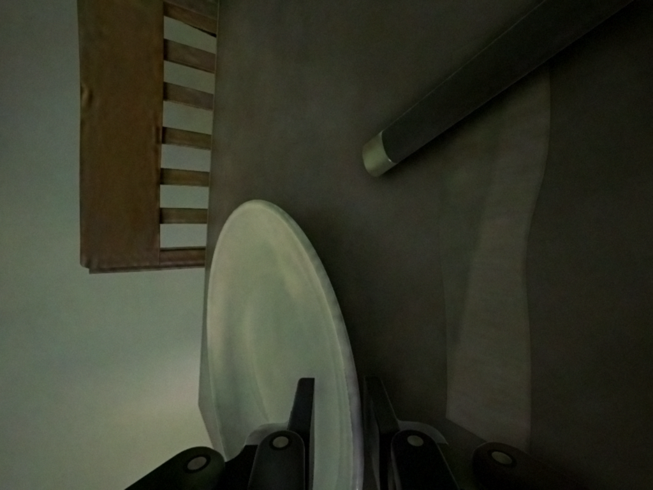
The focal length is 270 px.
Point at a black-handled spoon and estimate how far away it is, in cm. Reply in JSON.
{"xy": [567, 25], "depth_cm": 5.8}
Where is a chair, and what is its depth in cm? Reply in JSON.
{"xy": [120, 27], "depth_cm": 36.1}
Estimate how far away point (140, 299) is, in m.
1.031
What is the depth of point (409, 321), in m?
0.105
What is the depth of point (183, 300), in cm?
112.6
